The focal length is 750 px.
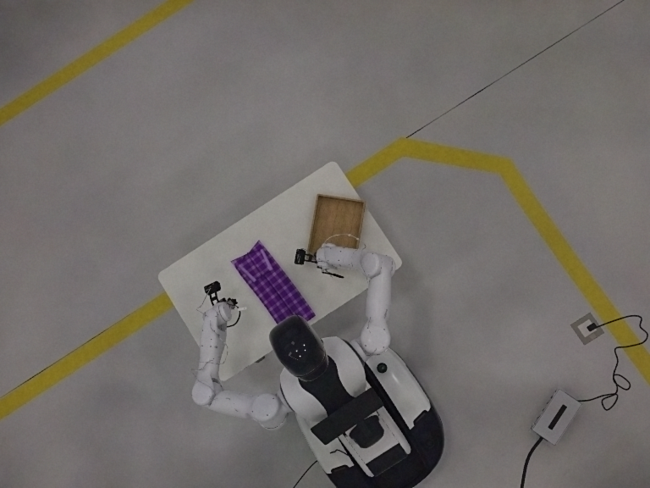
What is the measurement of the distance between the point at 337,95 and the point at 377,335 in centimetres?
186.8

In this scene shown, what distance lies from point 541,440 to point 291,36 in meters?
2.604

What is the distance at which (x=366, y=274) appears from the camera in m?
2.915

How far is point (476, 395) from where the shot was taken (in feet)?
12.794

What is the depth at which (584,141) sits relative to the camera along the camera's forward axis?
4055mm

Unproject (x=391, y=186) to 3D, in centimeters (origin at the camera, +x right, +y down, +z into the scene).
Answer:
(36.6, -31.4, 414.0)

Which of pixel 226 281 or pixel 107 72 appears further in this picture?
pixel 107 72

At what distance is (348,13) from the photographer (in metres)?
4.343

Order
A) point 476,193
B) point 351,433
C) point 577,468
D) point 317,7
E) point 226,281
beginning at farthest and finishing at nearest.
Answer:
point 317,7, point 476,193, point 577,468, point 226,281, point 351,433

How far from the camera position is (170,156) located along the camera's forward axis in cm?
432.6

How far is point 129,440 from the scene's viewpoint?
407.8 cm

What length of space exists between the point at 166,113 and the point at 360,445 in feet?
7.463

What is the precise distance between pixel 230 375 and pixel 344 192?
0.991 meters

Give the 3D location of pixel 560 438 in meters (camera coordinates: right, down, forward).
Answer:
(1.196, 0.985, 3.815)

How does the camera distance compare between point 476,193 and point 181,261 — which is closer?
point 181,261

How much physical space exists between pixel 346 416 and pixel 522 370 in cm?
145.0

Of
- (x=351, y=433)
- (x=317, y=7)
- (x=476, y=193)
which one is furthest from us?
(x=317, y=7)

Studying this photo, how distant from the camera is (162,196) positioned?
4291mm

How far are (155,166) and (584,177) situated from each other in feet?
7.824

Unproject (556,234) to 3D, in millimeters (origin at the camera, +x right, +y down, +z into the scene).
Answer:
(1228, -52, 3989)

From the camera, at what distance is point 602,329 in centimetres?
388.0

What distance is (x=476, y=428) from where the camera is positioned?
3.872 m

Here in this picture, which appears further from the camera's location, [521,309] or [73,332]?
[73,332]
